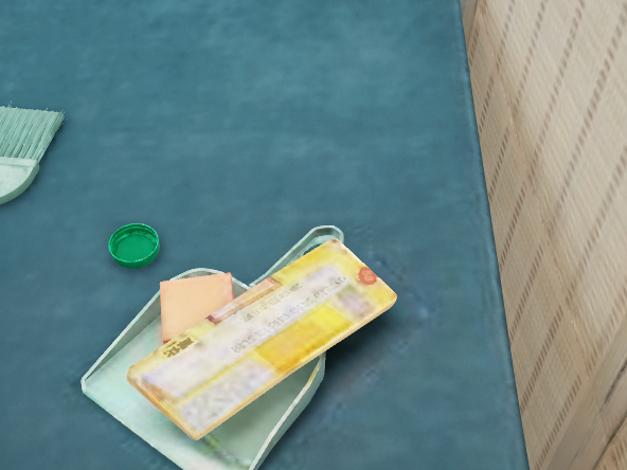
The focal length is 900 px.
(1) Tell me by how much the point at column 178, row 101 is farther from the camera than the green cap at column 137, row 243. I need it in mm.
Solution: 107 millimetres
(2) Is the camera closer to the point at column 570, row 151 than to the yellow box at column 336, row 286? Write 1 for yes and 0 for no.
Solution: 0
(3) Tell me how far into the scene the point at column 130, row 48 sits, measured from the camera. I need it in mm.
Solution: 861 millimetres
